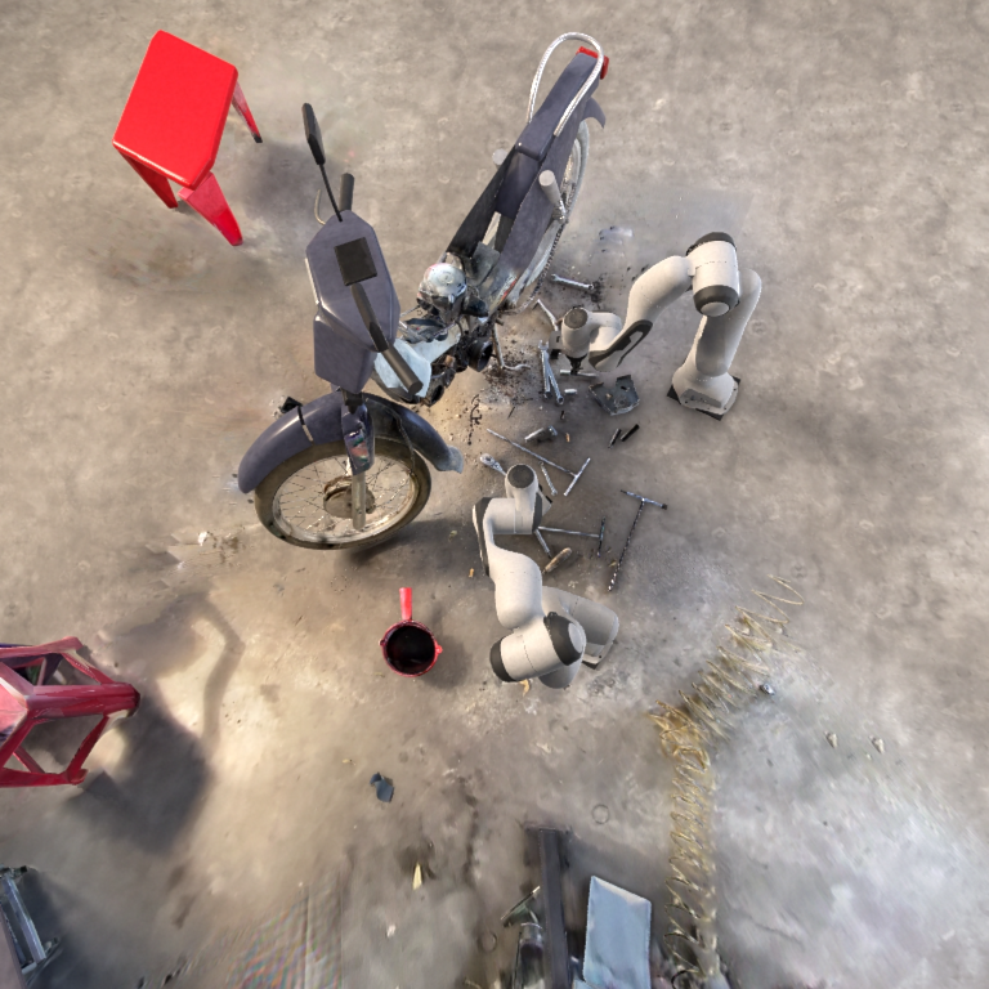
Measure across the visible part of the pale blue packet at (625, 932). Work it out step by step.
Physical size ≈ 18.0 cm
Edge pixels: (587, 932), (650, 932)
Size in the image = 650 - 587 = 63 px
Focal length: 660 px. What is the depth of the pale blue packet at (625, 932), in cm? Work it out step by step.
Depth = focal length · physical size / size in the image = 660 · 18.0 / 63 = 188.6 cm
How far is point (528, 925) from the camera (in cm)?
188.2
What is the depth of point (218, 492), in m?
2.314
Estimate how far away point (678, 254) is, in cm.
244.9
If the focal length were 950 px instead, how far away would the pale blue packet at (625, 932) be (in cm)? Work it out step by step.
Depth = focal length · physical size / size in the image = 950 · 18.0 / 63 = 271.4 cm
